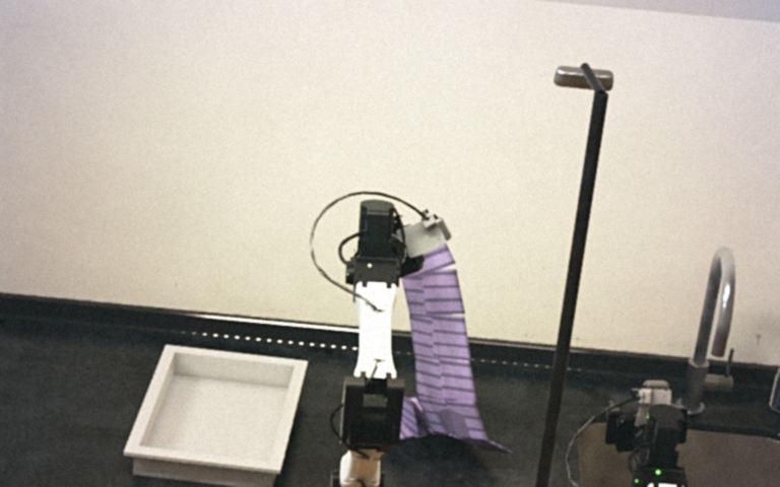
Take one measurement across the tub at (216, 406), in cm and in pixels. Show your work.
Real size ≈ 28.0 cm
Opposite edges: (141, 408), (291, 426)
Apparent size = √((291 − 141)² + (426 − 408)²) = 151 px
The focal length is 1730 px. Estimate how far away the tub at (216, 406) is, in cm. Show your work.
Depth = focal length × real size ÷ apparent size = 1730 × 28.0 ÷ 151 = 320.8 cm
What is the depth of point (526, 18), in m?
3.223
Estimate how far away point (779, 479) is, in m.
3.437
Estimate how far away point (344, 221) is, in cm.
344.5
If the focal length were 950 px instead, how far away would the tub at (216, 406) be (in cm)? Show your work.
Depth = focal length × real size ÷ apparent size = 950 × 28.0 ÷ 151 = 176.2 cm
